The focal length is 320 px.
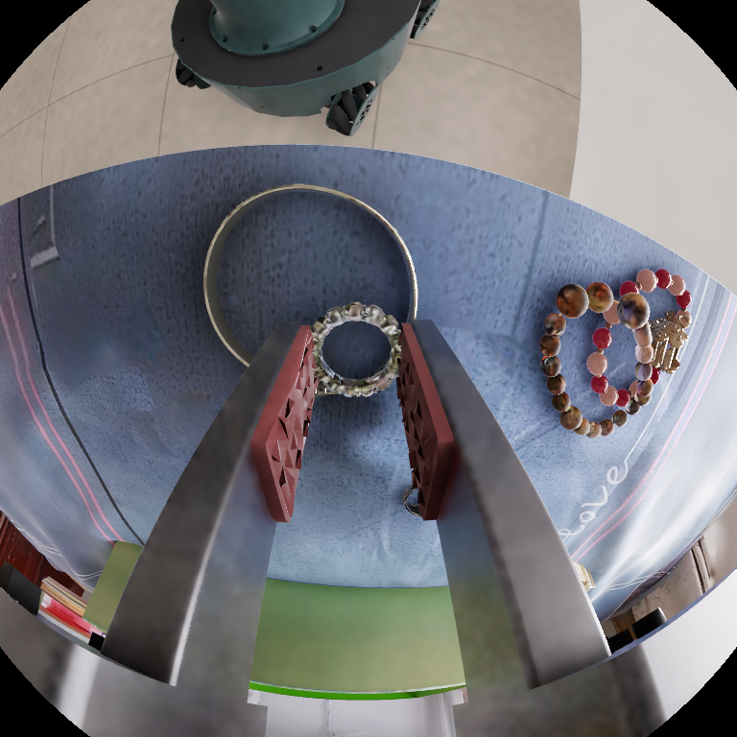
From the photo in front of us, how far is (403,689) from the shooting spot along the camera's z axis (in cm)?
11.6

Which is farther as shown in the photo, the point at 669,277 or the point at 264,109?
the point at 264,109

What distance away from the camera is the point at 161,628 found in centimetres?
1.5

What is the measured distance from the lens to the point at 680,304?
0.267 ft

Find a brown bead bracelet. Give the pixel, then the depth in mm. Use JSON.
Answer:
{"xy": [633, 315], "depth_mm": 72}

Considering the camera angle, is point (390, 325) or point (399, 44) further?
point (399, 44)

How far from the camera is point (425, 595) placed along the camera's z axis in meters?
0.18

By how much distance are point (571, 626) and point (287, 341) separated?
0.197ft

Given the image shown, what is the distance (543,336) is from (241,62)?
64.0 centimetres

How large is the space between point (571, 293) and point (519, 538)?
79 millimetres

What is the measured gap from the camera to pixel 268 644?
0.439 ft

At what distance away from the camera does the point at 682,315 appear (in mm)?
81

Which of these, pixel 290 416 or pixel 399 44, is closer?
pixel 290 416

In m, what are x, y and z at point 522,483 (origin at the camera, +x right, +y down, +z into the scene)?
(0.016, 0.012, 0.028)

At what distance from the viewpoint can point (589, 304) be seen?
0.263 ft

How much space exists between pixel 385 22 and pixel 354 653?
0.78 m

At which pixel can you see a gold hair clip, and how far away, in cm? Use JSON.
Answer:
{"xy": [659, 335], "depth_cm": 8.1}

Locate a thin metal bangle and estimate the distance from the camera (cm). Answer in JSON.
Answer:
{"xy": [249, 203], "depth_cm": 6.7}

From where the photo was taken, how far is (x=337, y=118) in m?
0.51

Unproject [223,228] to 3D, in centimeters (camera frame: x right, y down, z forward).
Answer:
(-3.7, -3.5, 6.9)
